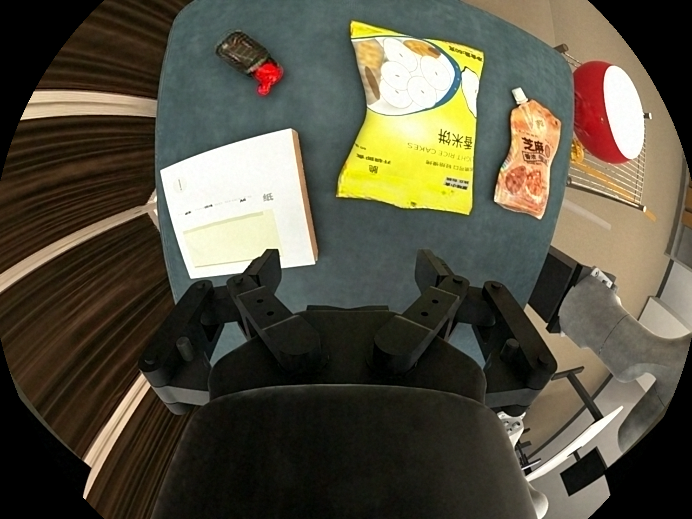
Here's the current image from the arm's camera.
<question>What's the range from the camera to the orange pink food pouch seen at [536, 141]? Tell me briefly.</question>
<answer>Approximately 25.3 centimetres.</answer>
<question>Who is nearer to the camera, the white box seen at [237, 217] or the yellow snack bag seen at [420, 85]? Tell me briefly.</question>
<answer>It looks like the yellow snack bag is nearer.</answer>
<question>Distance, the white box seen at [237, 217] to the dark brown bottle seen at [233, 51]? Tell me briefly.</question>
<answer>approx 22.2 centimetres</answer>
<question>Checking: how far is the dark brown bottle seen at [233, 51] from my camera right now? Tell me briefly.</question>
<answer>It's roughly 20.0 centimetres from the lens.</answer>
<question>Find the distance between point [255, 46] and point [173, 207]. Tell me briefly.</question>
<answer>Roughly 24.7 centimetres.</answer>
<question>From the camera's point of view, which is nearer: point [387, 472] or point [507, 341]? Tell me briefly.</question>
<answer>The closer one is point [387, 472].</answer>
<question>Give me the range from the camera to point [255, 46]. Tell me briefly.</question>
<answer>About 20.4 centimetres.</answer>
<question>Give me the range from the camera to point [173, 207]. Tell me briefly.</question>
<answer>I'd say 28.9 centimetres.</answer>
